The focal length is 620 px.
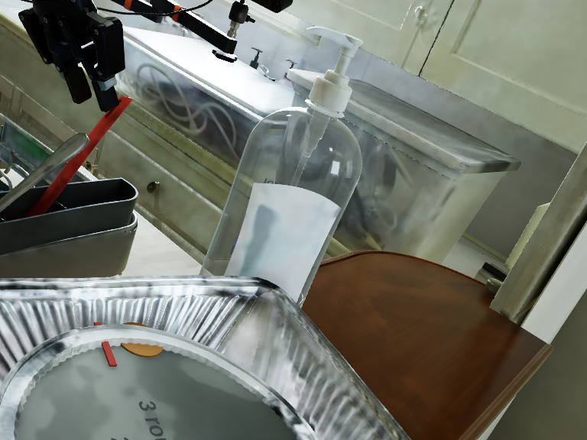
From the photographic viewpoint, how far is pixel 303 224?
507mm

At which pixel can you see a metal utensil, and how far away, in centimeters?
[65,156], 59.7 centimeters

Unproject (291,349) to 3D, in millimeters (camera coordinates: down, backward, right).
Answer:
(98, -468, -1)

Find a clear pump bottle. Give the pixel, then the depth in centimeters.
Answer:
(317,156), 48.4 centimeters

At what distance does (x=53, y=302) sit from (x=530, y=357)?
54.0 cm

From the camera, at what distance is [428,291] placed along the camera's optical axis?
0.779 meters

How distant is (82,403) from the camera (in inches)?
13.79

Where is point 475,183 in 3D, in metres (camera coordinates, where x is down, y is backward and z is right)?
(-0.069, -1.172, 0.346)

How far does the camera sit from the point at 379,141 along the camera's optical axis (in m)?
1.152

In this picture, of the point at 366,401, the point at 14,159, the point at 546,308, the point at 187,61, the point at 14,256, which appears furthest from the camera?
the point at 187,61

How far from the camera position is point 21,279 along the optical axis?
39.8 cm

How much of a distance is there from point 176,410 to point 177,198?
1143mm

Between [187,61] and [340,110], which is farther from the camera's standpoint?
[187,61]

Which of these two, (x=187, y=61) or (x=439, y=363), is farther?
(x=187, y=61)

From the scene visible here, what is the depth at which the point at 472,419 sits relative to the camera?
55.7cm

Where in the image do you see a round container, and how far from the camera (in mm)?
(64, 343), 378 mm

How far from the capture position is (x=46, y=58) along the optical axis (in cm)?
66.7

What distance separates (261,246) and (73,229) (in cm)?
24.2

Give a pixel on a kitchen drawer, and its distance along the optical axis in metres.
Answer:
(185, 212), 1.484 metres

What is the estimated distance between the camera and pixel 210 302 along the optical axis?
47.5 centimetres

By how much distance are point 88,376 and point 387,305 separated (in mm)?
404
